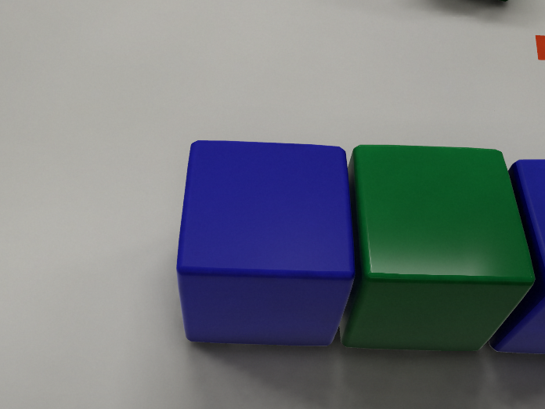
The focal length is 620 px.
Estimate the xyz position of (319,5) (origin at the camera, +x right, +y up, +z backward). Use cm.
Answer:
(2.4, 10.1, -31.5)

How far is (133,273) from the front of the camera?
222 mm

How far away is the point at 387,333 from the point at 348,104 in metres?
0.116

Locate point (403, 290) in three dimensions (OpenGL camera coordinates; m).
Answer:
(0.037, -0.024, -0.174)

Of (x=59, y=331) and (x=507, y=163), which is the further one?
(x=507, y=163)

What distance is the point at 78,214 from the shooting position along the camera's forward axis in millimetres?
235

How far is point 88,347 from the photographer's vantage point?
0.674 ft

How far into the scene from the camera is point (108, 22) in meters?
0.298

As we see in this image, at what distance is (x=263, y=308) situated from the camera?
18.5 cm

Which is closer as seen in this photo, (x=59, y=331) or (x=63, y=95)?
(x=59, y=331)

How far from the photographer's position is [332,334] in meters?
0.201

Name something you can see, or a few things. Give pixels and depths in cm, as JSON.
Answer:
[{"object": "blue cube", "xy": [286, 255], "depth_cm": 17.2}]

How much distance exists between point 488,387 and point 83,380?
133mm

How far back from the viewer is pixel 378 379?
20.5 cm

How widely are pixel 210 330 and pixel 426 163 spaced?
0.285 feet

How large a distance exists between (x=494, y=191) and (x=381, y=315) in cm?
5.1

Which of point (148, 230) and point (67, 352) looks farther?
point (148, 230)

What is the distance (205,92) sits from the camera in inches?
10.83
